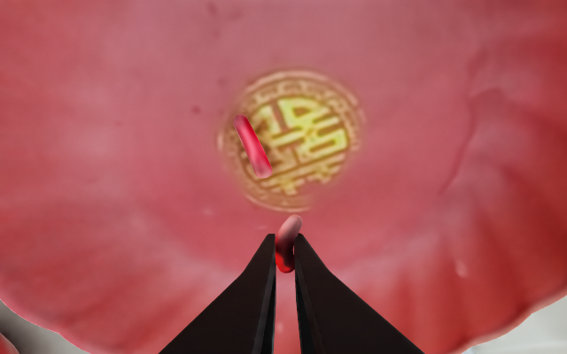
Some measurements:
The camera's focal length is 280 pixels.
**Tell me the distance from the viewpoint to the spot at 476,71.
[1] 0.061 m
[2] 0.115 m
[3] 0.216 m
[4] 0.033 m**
2

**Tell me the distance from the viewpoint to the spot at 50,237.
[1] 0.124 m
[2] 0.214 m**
1

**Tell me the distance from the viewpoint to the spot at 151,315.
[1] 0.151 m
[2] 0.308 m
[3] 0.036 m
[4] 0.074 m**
1

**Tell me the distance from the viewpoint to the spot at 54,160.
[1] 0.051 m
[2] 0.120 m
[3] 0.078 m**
2

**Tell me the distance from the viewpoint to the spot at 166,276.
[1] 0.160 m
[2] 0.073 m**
1

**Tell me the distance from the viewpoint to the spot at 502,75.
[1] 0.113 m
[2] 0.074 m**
1

